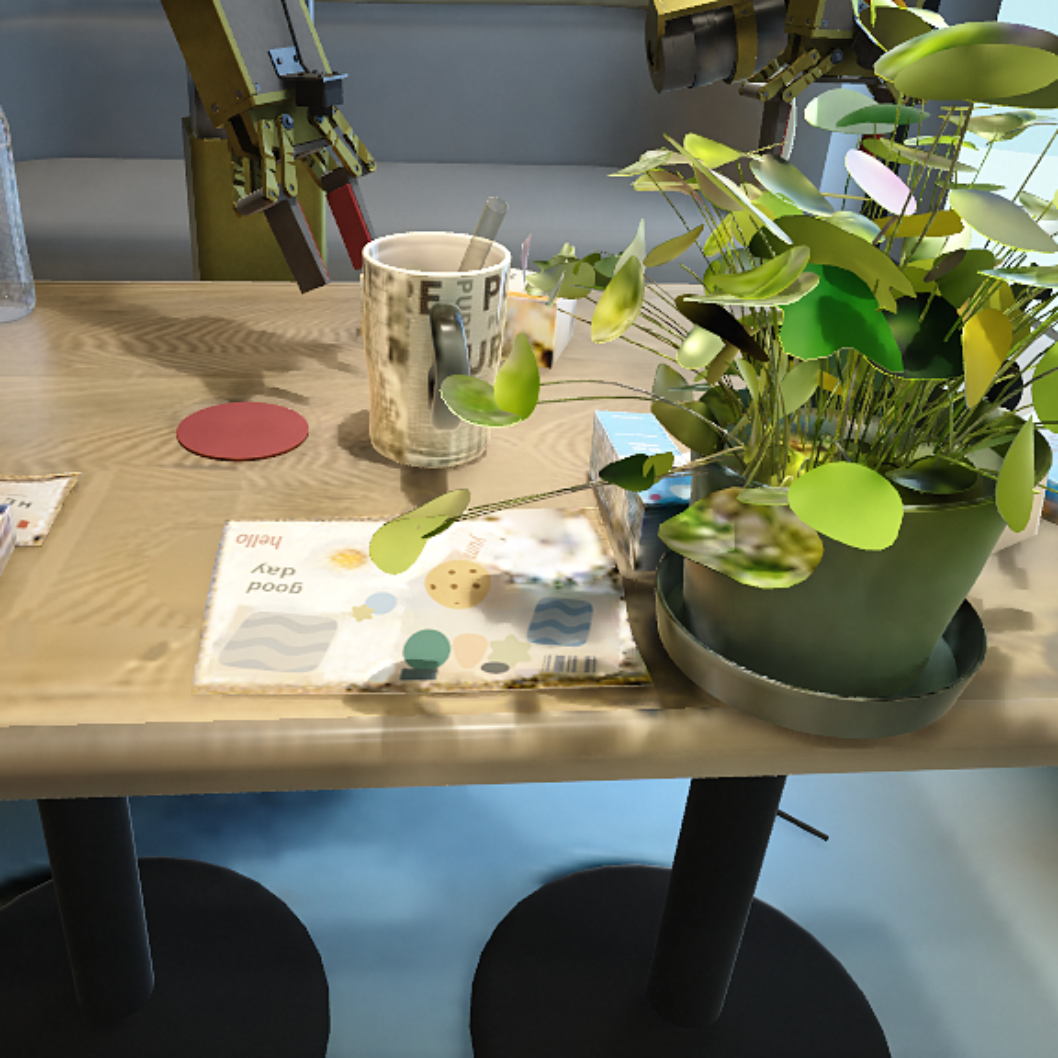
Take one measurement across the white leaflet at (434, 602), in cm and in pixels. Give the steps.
Real size ≈ 21.7 cm
Edges: (205, 610), (624, 596)
Size in pixels = √((624 − 205)² + (610 − 596)²) = 419 px
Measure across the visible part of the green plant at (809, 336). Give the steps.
Real size ≈ 29.8 cm
Edges: (679, 668), (936, 13)
Size in pixels = √((936 − 679)² + (668 − 13)²) = 704 px
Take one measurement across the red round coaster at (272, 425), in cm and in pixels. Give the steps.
Real size ≈ 8.8 cm
Edges: (176, 431), (308, 431)
Size in pixels = 308 − 176 = 132 px
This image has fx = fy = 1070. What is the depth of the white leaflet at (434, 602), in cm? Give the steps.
Distance from the camera = focal length × real size / size in pixels = 1070 × 21.7 / 419 = 55.4 cm
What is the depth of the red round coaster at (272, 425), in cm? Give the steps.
Distance from the camera = focal length × real size / size in pixels = 1070 × 8.8 / 132 = 71.3 cm
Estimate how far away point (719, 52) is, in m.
0.981
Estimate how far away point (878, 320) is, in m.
0.377
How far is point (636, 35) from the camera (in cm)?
239.8
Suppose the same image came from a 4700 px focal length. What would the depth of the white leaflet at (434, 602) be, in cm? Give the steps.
Distance from the camera = focal length × real size / size in pixels = 4700 × 21.7 / 419 = 243.4 cm
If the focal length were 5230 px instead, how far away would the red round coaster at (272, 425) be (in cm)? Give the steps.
Distance from the camera = focal length × real size / size in pixels = 5230 × 8.8 / 132 = 348.7 cm
